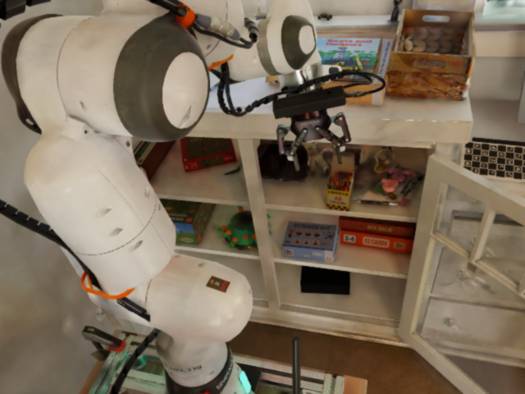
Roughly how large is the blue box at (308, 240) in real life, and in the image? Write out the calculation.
True span: about 20.4 cm
Edge pixels: (283, 238), (337, 244)
Span in pixels = sqrt((337 - 283)^2 + (244 - 238)^2) = 54 px
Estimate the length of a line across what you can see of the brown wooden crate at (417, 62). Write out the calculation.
True span: about 19.2 cm
Edge pixels: (390, 52), (475, 56)
Span in pixels = sqrt((475 - 390)^2 + (56 - 52)^2) = 85 px
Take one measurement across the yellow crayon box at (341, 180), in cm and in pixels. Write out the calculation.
True span: about 8.3 cm
Edge pixels: (328, 179), (353, 181)
Span in pixels = sqrt((353 - 328)^2 + (181 - 179)^2) = 25 px
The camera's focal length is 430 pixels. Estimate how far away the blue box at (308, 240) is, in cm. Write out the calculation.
Distance from the camera = focal length * true span / span in pixels = 430 * 20.4 / 54 = 162.4 cm
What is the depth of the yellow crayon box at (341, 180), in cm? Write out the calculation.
Distance from the camera = focal length * true span / span in pixels = 430 * 8.3 / 25 = 142.8 cm
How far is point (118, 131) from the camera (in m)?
0.403
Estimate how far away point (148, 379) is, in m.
0.888
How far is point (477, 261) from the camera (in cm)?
114.7
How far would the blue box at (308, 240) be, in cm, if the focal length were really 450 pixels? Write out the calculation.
Distance from the camera = focal length * true span / span in pixels = 450 * 20.4 / 54 = 170.0 cm
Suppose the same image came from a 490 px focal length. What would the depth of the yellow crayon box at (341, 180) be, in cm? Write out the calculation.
Distance from the camera = focal length * true span / span in pixels = 490 * 8.3 / 25 = 162.7 cm
